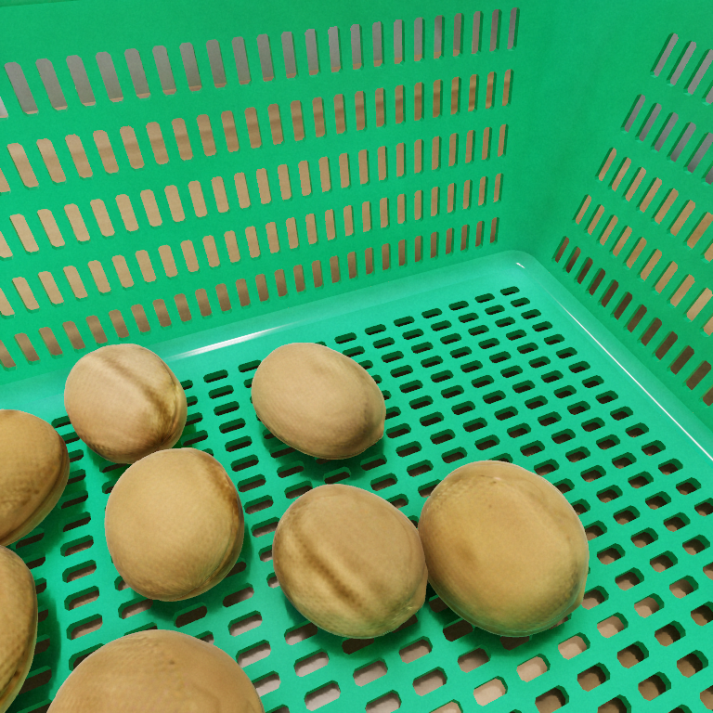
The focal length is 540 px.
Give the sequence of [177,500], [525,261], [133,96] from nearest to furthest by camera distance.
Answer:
[177,500], [133,96], [525,261]

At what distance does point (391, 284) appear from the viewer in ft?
0.68

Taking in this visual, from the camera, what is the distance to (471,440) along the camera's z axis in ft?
0.55

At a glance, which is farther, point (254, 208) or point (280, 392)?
point (254, 208)

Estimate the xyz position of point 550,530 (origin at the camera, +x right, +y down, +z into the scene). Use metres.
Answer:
(0.040, 0.036, 0.112)

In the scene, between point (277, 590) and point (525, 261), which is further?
point (525, 261)

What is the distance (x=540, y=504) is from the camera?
0.378 feet

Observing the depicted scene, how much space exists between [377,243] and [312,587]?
0.12 metres

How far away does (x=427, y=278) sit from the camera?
0.699 feet

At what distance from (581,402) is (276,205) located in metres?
0.12

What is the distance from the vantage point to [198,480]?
12.3 cm

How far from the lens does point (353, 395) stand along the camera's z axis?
14.2cm

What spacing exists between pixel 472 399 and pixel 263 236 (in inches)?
3.40

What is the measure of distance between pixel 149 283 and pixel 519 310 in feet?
0.43

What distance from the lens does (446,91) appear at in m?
0.17

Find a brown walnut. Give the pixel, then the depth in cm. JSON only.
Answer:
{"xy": [199, 517], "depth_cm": 11.8}

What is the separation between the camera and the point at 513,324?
20.1 cm

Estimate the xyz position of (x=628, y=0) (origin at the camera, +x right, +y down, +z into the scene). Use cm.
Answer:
(8.5, -11.1, 16.8)

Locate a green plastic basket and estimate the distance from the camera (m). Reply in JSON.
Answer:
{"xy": [563, 74], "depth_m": 0.186}
